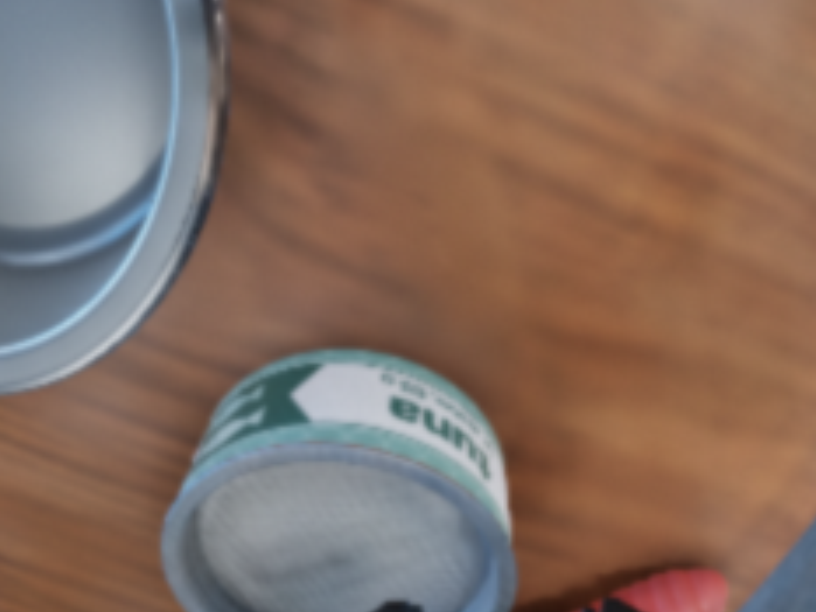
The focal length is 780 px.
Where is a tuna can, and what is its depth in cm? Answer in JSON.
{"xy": [351, 445], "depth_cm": 11.9}
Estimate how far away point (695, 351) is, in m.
0.148
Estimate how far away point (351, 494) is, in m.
0.134
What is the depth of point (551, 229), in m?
0.136
